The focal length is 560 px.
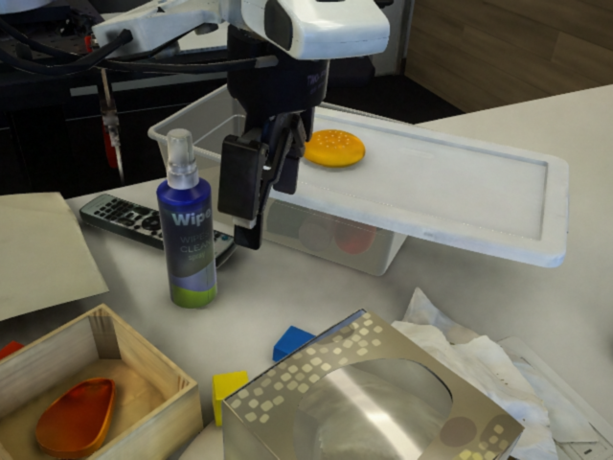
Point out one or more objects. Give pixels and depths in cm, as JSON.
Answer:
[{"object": "toy steak", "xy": [77, 416], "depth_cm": 46.8}, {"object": "toy bun", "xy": [335, 154], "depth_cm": 60.9}, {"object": "remote control", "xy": [141, 222], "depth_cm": 68.3}, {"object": "white bin lid", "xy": [402, 162], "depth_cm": 63.5}, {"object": "spray bottle", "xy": [183, 271], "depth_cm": 56.4}]

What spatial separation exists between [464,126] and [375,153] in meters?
0.41

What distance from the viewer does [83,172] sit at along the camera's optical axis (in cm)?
225.3

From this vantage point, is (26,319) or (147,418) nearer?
(147,418)

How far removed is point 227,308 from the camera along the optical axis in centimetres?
59.9

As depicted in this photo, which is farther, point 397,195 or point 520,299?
point 520,299

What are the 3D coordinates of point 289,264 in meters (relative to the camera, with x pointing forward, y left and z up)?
(0.663, 0.020, -0.040)

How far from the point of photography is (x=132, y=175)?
225.1 centimetres

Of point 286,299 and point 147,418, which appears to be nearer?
point 147,418

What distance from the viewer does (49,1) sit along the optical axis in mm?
805

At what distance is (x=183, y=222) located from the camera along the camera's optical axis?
52.9cm

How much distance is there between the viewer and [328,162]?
23.95 inches

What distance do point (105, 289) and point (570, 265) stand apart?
53.6 centimetres

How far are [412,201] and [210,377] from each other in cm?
26.3

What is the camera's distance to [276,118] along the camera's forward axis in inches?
15.95

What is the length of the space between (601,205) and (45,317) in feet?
2.42

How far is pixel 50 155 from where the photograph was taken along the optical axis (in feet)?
2.82

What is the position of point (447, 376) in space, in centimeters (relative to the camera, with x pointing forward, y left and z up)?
(30.9, -7.8, -8.1)
